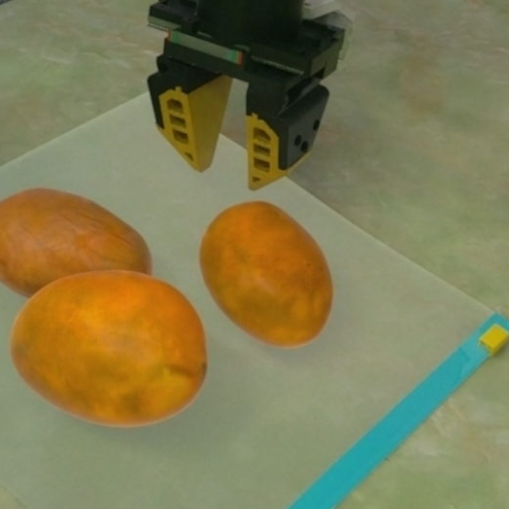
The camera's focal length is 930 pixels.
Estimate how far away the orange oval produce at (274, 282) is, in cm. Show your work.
Actual size ≈ 8.3 cm
Edges: (212, 220), (322, 330)
Size in the image = sqrt((322 - 212)^2 + (330 - 220)^2) = 156 px
Distance from the camera = focal length * actual size / size in the image = 930 * 8.3 / 156 = 49.5 cm
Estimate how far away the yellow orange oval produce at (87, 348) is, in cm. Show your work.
Actual size ≈ 9.3 cm
Edges: (9, 348), (206, 348)
Size in the image = 206 - 9 = 197 px
Distance from the camera = focal length * actual size / size in the image = 930 * 9.3 / 197 = 43.9 cm
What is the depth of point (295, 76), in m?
0.49
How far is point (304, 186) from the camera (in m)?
0.61
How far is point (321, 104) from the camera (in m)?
0.53
